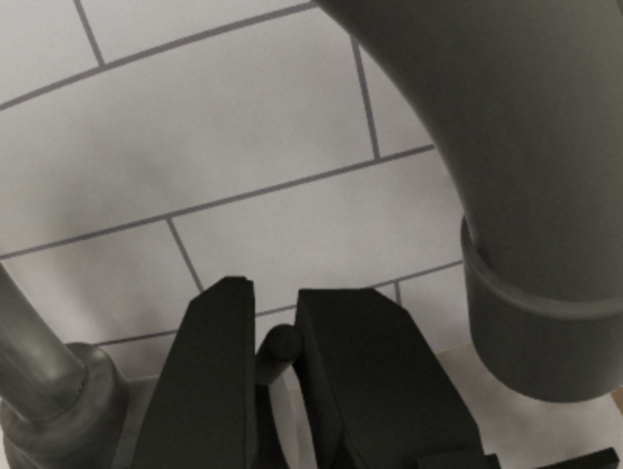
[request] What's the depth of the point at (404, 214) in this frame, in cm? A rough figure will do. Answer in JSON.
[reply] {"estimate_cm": 12}
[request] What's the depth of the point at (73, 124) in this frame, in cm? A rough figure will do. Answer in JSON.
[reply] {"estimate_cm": 9}
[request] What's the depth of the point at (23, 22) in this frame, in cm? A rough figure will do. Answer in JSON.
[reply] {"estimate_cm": 8}
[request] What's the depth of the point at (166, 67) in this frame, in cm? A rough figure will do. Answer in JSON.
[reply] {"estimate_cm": 9}
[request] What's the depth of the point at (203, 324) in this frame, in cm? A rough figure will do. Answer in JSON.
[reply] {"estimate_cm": 7}
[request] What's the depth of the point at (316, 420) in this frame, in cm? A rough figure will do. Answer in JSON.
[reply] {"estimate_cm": 8}
